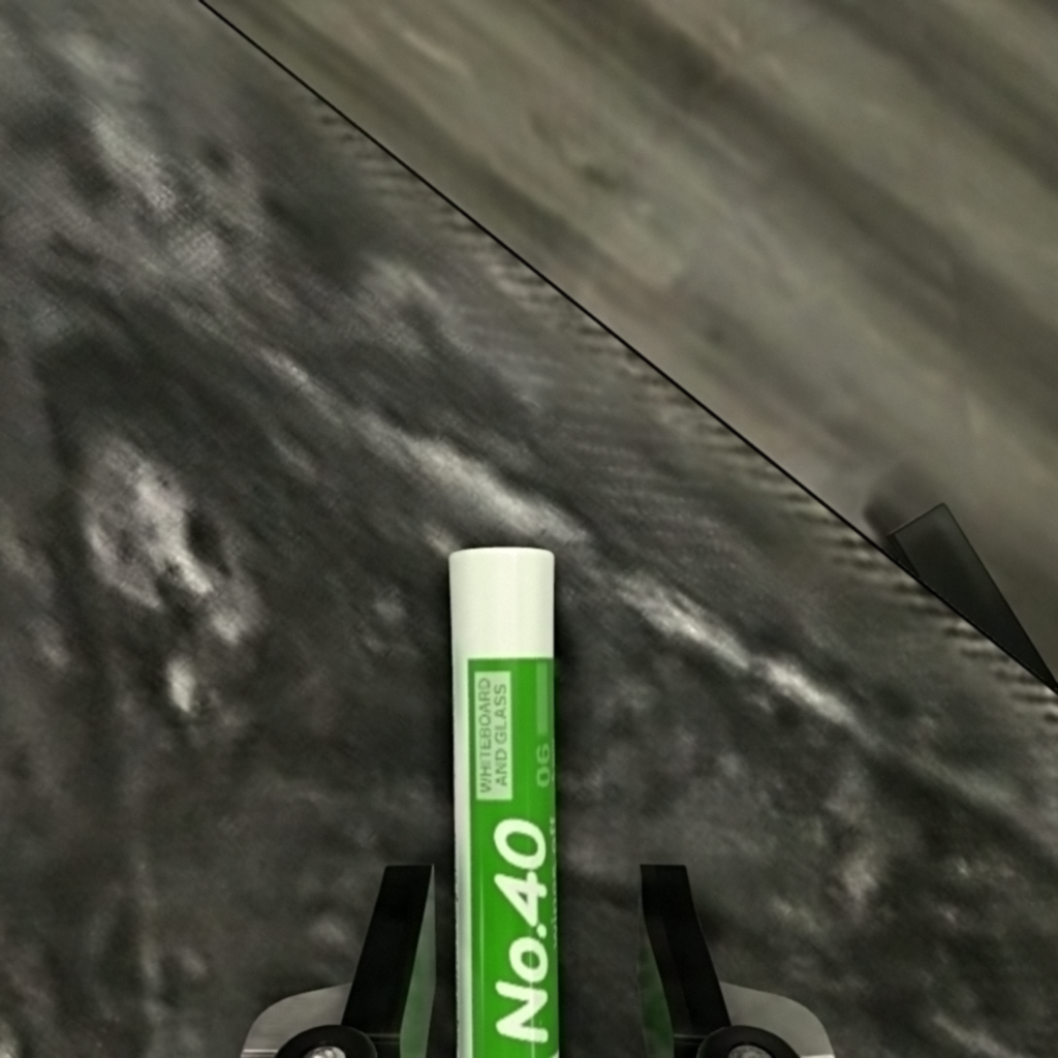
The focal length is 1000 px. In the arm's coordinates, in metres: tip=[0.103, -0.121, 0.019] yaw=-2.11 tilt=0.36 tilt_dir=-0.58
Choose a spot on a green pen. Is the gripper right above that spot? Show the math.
Green pen: pixel (488, 633)
Spot straight below the gripper: (532, 913)
Error right in the image ~ -0.007 m
Error up in the image ~ 0.045 m
Image right, in the arm's axes = (cos(yaw), sin(yaw)) = (cos(-2.11), sin(-2.11)) = (-0.513, -0.858)
Image up, in the arm's axes = (-sin(yaw), cos(yaw)) = (0.858, -0.513)
Move = error right * image right + error up * image up = -0.007 * (-0.513, -0.858) + 0.045 * (0.858, -0.513) = (0.042, -0.017) m
Goal = tip + move = (0.103, -0.121) + (0.042, -0.017) = (0.145, -0.138) m
Length of the move = sqrt(0.042**2 + (-0.017)**2) = 0.045 m
Lined up (within 0.02 m)? 0.045 >= 0.02, so no
